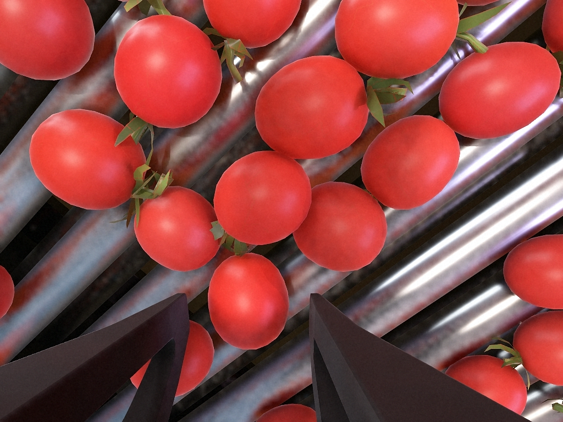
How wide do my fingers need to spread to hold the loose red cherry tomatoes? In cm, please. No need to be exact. 3
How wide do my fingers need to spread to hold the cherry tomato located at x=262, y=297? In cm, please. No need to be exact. 3
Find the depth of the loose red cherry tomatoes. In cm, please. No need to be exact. 9
